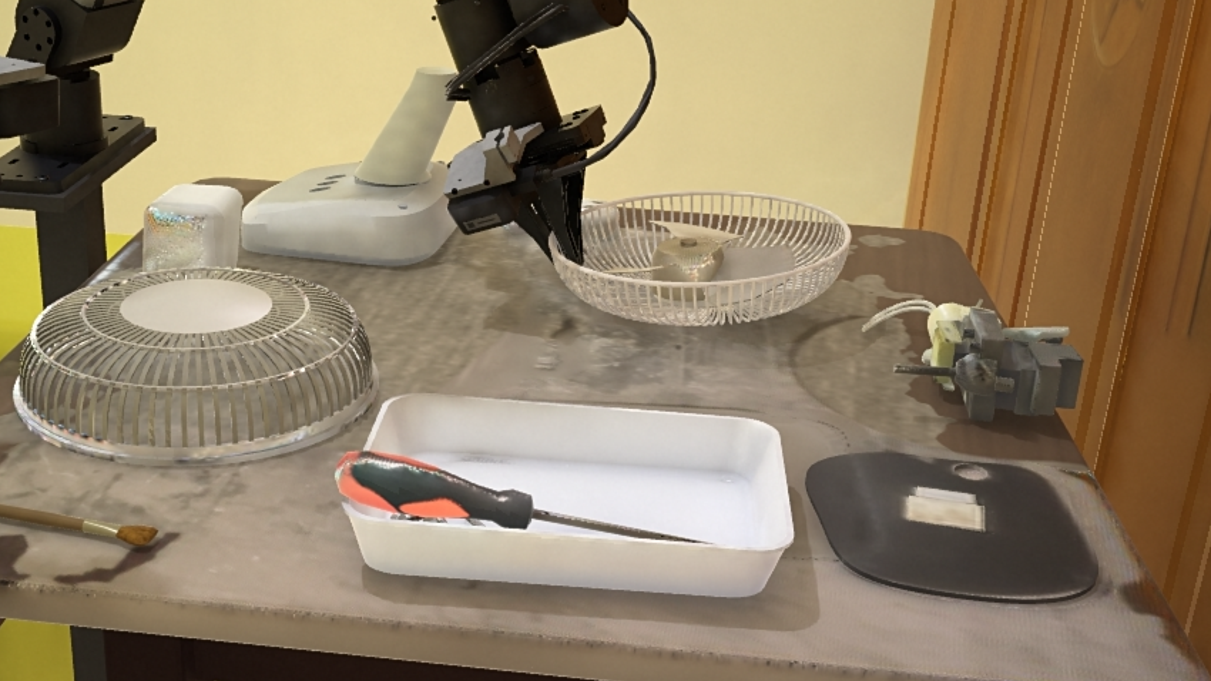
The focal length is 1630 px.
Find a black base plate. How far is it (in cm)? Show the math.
Position in the image: (1036, 556)
Endpoints: (816, 514), (1091, 543)
Span in the image = √((1091 - 816)² + (543 - 514)²) = 277 px
True span ≈ 14.0 cm
Distance from the camera = focal length × true span / span in the image = 1630 × 14.0 / 277 = 82.4 cm
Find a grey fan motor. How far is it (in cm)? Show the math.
Position in the image: (953, 354)
Endpoints: (932, 344), (1078, 393)
Span in the image = √((1078 - 932)² + (393 - 344)²) = 154 px
True span ≈ 9.1 cm
Distance from the camera = focal length × true span / span in the image = 1630 × 9.1 / 154 = 96.3 cm
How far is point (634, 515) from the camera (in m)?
0.844
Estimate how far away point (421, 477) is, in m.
0.774
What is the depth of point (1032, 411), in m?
0.958
